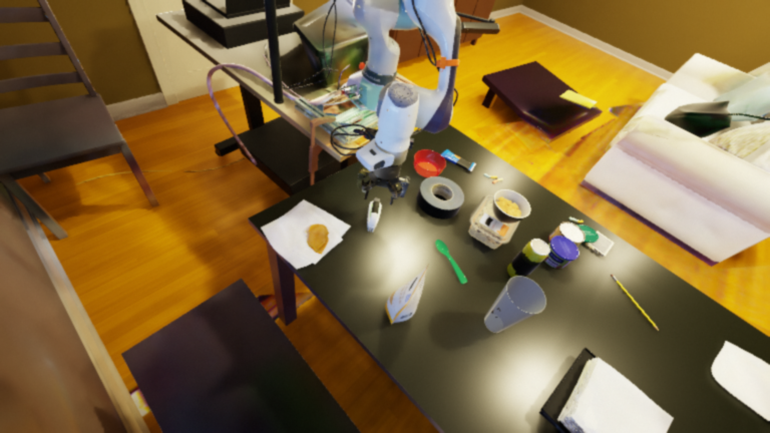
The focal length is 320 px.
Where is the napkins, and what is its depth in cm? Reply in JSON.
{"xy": [290, 235], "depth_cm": 93.2}
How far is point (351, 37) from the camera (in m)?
1.334
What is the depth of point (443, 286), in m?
0.920
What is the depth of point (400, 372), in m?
0.752
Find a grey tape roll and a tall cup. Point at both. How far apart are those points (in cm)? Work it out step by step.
Grey tape roll: pixel (438, 185), depth ≈ 112.0 cm
Tall cup: pixel (509, 312), depth ≈ 74.7 cm
Offset in the image plane ≈ 34.3 cm
Depth offset = 112.0 - 74.7 = 37.3 cm
Total distance = √(offset in the image plane² + depth offset²) = √(34.3² + 37.3²) = 50.7 cm
